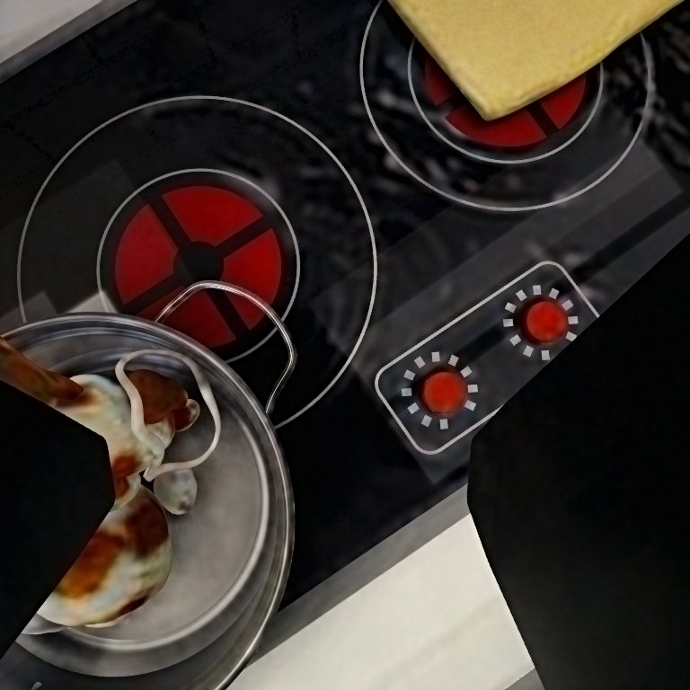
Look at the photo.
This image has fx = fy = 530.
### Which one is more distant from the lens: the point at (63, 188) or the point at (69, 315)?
point at (63, 188)

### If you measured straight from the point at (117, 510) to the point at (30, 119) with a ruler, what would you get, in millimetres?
124

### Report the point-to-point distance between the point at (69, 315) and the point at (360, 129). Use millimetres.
100

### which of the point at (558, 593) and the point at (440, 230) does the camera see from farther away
point at (440, 230)

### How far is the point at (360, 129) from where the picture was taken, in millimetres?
166

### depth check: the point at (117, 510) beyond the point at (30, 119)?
no

